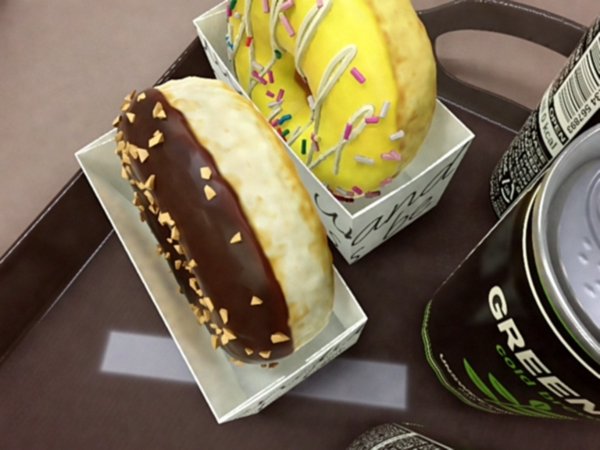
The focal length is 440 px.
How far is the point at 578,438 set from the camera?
0.537 feet

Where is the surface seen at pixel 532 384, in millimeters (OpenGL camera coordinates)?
(48, -33, -92)

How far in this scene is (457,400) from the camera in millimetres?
172

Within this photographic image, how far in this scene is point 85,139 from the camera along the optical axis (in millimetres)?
236

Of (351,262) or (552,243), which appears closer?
(552,243)

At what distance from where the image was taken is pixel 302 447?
0.559ft

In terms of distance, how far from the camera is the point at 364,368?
179 mm

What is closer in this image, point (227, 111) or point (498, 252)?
point (498, 252)

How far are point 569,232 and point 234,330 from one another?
0.267ft

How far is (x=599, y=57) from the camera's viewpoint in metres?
0.110

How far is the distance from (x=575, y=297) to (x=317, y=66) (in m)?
0.095

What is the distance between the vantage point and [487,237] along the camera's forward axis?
0.350ft

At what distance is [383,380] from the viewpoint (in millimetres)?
177

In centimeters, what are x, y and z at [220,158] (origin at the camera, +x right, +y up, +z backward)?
(-1.9, 1.6, -10.7)

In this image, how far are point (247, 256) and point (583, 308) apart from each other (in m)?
0.068

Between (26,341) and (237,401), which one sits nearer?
(237,401)

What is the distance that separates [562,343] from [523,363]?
1.8 centimetres
